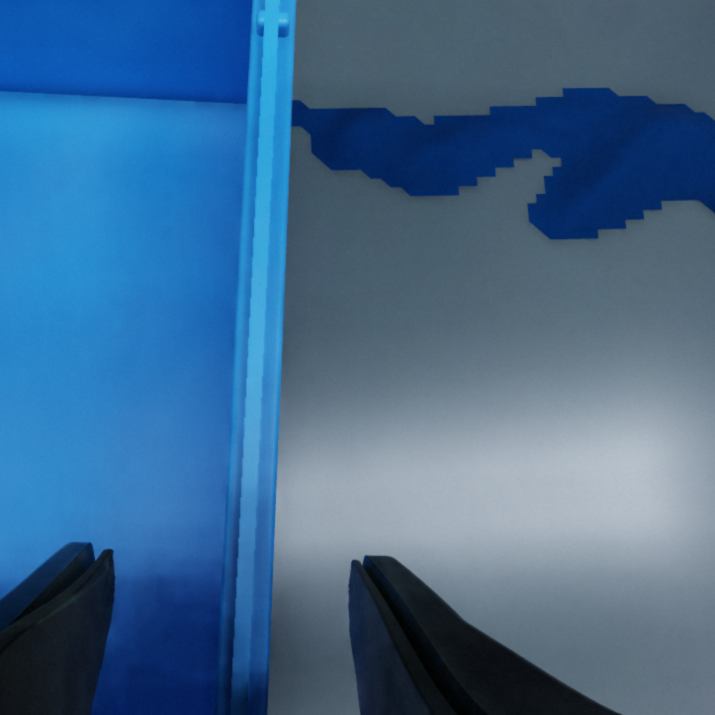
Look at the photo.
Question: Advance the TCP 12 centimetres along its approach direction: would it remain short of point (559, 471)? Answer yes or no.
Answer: No.

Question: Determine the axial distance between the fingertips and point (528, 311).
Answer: Roughly 11.1 centimetres.

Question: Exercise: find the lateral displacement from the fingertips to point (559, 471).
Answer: 8.8 centimetres to the right.

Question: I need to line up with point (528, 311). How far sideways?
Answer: 8.2 centimetres to the right.

